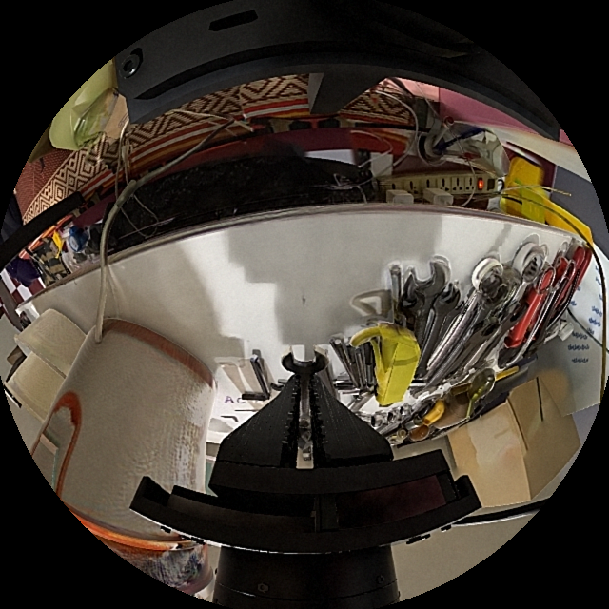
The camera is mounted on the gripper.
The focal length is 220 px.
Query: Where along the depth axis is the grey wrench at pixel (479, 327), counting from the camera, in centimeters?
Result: ~13.2 centimeters
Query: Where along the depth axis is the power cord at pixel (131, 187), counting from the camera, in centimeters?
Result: ~10.6 centimeters
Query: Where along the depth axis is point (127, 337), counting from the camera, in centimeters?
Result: ~13.2 centimeters
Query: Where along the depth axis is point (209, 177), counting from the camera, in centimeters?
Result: ~34.3 centimeters
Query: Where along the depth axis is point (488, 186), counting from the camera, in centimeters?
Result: ~32.2 centimeters
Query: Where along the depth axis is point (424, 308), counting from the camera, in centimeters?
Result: ~13.2 centimeters
